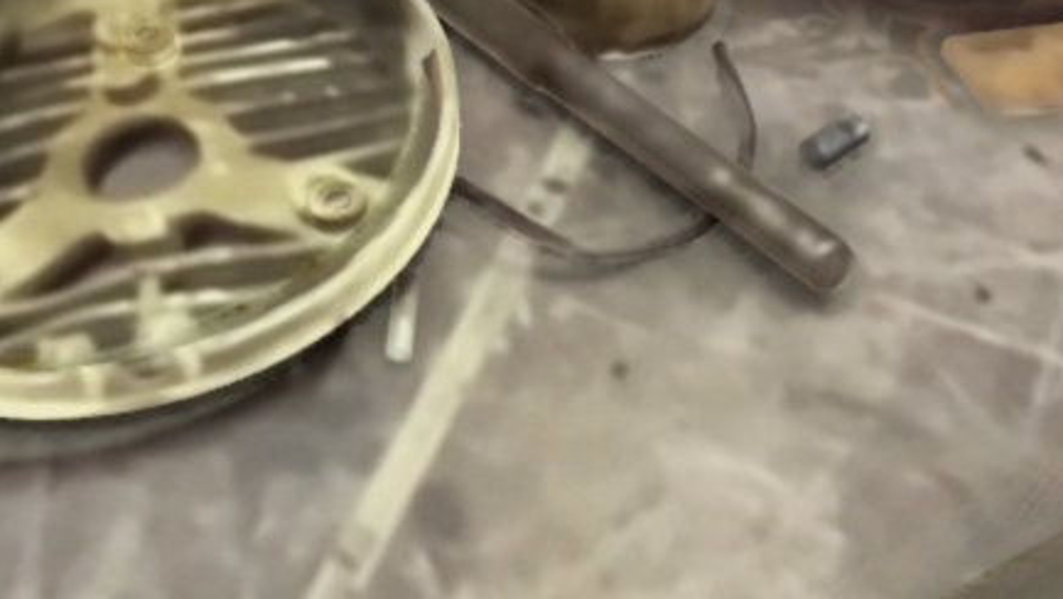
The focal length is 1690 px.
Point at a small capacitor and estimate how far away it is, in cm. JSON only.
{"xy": [816, 146], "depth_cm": 29.9}
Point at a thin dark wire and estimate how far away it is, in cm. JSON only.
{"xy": [484, 197], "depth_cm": 29.6}
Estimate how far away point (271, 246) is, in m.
0.289
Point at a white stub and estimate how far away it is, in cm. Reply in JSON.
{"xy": [406, 322], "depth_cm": 27.5}
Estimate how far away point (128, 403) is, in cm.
26.2
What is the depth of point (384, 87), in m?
0.317
